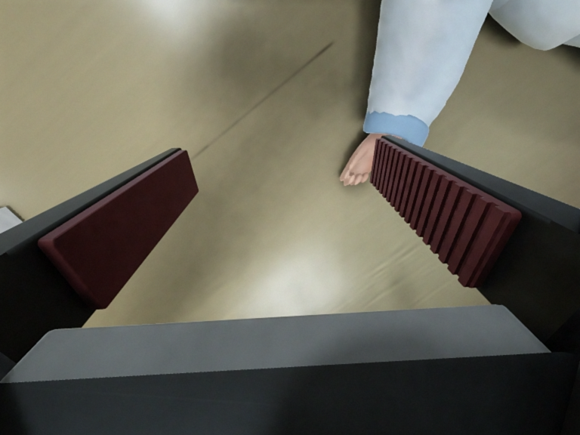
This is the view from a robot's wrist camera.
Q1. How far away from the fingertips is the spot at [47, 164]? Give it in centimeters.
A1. 24.6 cm.

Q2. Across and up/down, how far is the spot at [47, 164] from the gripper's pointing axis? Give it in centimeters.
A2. 22.6 cm to the left and 3.1 cm down.

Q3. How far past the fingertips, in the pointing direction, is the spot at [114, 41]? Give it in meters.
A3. 0.132 m.

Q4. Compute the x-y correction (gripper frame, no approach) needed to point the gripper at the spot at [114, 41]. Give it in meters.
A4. 0.148 m to the left and 0.067 m up.

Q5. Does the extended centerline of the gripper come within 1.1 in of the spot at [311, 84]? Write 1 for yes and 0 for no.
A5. 0

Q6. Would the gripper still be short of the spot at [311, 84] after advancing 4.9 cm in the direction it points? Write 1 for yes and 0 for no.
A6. 1

